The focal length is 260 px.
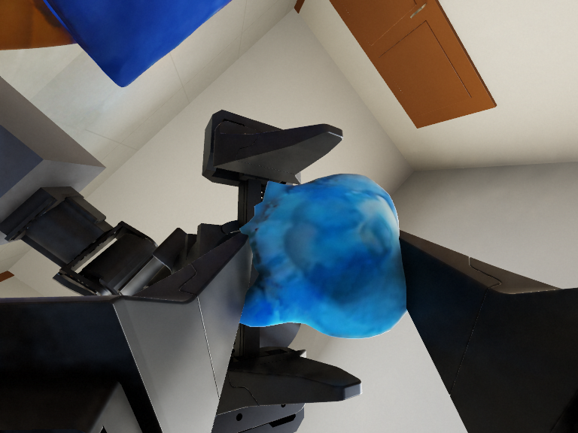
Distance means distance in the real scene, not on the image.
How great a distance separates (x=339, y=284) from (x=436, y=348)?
0.109 ft

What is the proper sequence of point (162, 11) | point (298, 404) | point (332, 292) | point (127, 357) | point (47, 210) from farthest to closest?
1. point (47, 210)
2. point (162, 11)
3. point (298, 404)
4. point (332, 292)
5. point (127, 357)

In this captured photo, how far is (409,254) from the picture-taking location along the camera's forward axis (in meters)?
0.087

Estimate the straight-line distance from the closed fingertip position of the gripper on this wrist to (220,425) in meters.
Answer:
0.094

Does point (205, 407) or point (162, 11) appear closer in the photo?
point (205, 407)

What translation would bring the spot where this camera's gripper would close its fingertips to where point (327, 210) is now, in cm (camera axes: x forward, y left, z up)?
(-2.1, -0.2, 1.3)

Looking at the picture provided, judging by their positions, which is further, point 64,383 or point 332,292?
point 332,292

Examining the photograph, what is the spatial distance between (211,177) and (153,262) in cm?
20.8

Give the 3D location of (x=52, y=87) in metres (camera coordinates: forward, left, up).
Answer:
(1.284, 1.175, 0.641)

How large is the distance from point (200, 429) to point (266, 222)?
6.2 centimetres

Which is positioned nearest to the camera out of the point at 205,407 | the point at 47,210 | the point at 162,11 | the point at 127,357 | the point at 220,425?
the point at 127,357

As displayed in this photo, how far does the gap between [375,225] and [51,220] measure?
0.354 meters

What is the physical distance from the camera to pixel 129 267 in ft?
0.985

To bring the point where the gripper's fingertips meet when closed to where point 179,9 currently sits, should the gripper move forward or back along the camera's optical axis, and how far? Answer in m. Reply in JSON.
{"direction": "forward", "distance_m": 0.080}

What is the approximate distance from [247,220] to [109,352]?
12.3cm

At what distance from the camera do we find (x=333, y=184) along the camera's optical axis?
100mm

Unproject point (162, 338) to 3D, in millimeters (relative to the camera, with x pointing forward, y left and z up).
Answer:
(46, 22, -22)

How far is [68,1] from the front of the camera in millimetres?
123

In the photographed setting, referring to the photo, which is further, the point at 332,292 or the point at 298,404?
the point at 298,404

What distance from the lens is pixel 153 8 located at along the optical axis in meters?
0.171

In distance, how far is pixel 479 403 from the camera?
0.204 feet

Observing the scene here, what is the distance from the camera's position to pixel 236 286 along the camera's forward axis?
3.35 inches

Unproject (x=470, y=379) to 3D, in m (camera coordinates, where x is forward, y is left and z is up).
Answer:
(0.064, -0.045, -0.041)

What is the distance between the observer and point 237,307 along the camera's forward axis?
8.6cm

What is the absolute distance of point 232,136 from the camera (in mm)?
139

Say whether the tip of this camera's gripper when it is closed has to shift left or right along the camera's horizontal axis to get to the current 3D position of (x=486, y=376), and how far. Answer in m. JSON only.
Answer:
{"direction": "right", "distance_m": 0.035}

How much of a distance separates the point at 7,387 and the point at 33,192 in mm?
334
